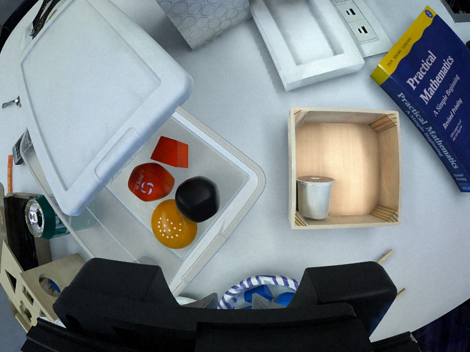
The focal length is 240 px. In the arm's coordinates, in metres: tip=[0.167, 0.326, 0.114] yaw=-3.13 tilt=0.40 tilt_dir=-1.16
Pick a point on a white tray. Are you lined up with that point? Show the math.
White tray: at (316, 33)
Spot straight below the gripper: (256, 236)
Error right in the picture ≈ 0.088 m
Error up in the picture ≈ 0.287 m
Picture right, in the arm's axes = (cos(yaw), sin(yaw)) = (cos(-3.13), sin(-3.13)) = (-1.000, -0.012)
Picture up, in the arm's axes = (-sin(yaw), cos(yaw)) = (0.012, -1.000)
Move = error right * picture right + error up * picture up = 0.088 * (-1.000, -0.012) + 0.287 * (0.012, -1.000) = (-0.085, -0.288) m
Goal = tip + move = (0.167, 0.326) + (-0.085, -0.288) = (0.082, 0.038) m
Distance to move = sqrt((-0.085)^2 + (-0.288)^2) = 0.300 m
Lined up (within 0.02 m)? 0.300 >= 0.02, so no
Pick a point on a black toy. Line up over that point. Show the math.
Black toy: at (198, 192)
Spot straight below the gripper: (256, 236)
Error right in the picture ≈ -0.064 m
Error up in the picture ≈ 0.062 m
Picture right, in the arm's axes = (cos(yaw), sin(yaw)) = (cos(-3.13), sin(-3.13)) = (-1.000, -0.012)
Picture up, in the arm's axes = (-sin(yaw), cos(yaw)) = (0.012, -1.000)
Move = error right * picture right + error up * picture up = -0.064 * (-1.000, -0.012) + 0.062 * (0.012, -1.000) = (0.065, -0.061) m
Goal = tip + move = (0.167, 0.326) + (0.065, -0.061) = (0.232, 0.265) m
Distance to move = sqrt(0.065^2 + (-0.061)^2) = 0.089 m
Already lined up (within 0.02 m)? 0.089 >= 0.02, so no
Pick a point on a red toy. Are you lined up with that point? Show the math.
Red toy: at (158, 182)
Spot straight below the gripper: (256, 236)
Error right in the picture ≈ -0.122 m
Error up in the picture ≈ 0.071 m
Picture right, in the arm's axes = (cos(yaw), sin(yaw)) = (cos(-3.13), sin(-3.13)) = (-1.000, -0.012)
Picture up, in the arm's axes = (-sin(yaw), cos(yaw)) = (0.012, -1.000)
Move = error right * picture right + error up * picture up = -0.122 * (-1.000, -0.012) + 0.071 * (0.012, -1.000) = (0.123, -0.070) m
Goal = tip + move = (0.167, 0.326) + (0.123, -0.070) = (0.290, 0.256) m
Distance to move = sqrt(0.123^2 + (-0.070)^2) = 0.142 m
Lined up (within 0.02 m)? 0.142 >= 0.02, so no
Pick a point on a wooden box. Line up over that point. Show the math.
Wooden box: at (353, 154)
Spot straight below the gripper: (256, 236)
Error right in the picture ≈ 0.128 m
Error up in the picture ≈ 0.112 m
Picture right, in the arm's axes = (cos(yaw), sin(yaw)) = (cos(-3.13), sin(-3.13)) = (-1.000, -0.012)
Picture up, in the arm's axes = (-sin(yaw), cos(yaw)) = (0.012, -1.000)
Move = error right * picture right + error up * picture up = 0.128 * (-1.000, -0.012) + 0.112 * (0.012, -1.000) = (-0.127, -0.114) m
Goal = tip + move = (0.167, 0.326) + (-0.127, -0.114) = (0.040, 0.212) m
Distance to move = sqrt((-0.127)^2 + (-0.114)^2) = 0.171 m
Already lined up (within 0.02 m)? 0.171 >= 0.02, so no
